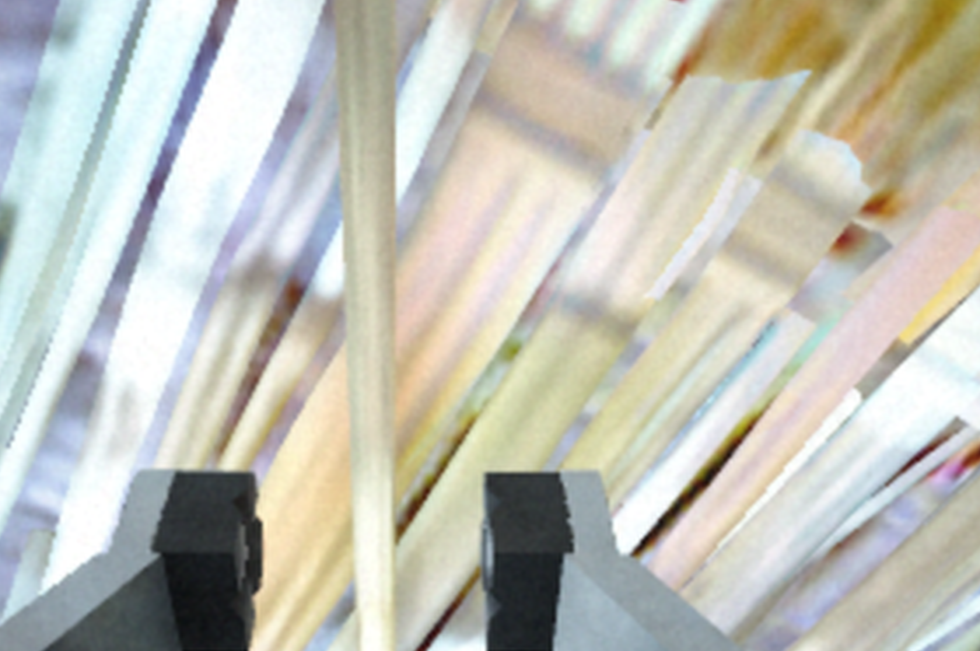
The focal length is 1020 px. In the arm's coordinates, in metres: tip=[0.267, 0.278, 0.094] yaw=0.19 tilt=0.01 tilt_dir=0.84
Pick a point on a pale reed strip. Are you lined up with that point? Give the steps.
Pale reed strip: at (365, 243)
Where the gripper would land: (378, 357)
Offset right in the image ≈ -0.001 m
Offset up in the image ≈ 0.021 m
Image right, in the arm's axes = (cos(yaw), sin(yaw)) = (cos(0.19), sin(0.19)) = (0.982, 0.189)
Image up, in the arm's axes = (-sin(yaw), cos(yaw)) = (-0.189, 0.982)
Move = offset right × image right + offset up × image up = -0.001 × (0.982, 0.189) + 0.021 × (-0.189, 0.982) = (-0.005, 0.020) m
New position = tip + move = (0.267, 0.278) + (-0.005, 0.020) = (0.262, 0.298) m
Distance to move = √((-0.005)² + 0.020²) = 0.021 m
Lined up (within 0.02 m)? 0.021 ≥ 0.02, so no
